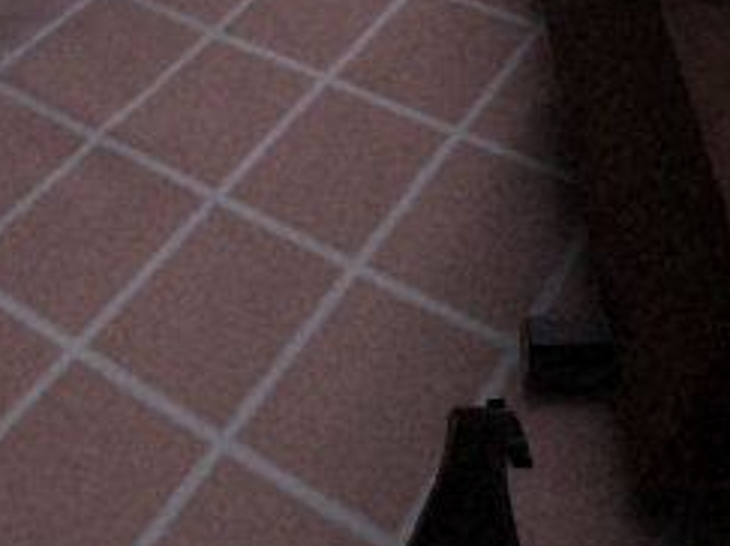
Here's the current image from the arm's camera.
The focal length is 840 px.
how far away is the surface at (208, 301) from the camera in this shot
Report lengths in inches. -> 7.2
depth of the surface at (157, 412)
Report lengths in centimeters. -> 16.8
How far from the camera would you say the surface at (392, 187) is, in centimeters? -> 20.1
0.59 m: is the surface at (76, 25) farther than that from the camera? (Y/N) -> N.
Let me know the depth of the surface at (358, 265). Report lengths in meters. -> 0.188
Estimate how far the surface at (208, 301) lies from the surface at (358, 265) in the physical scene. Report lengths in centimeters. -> 3.4
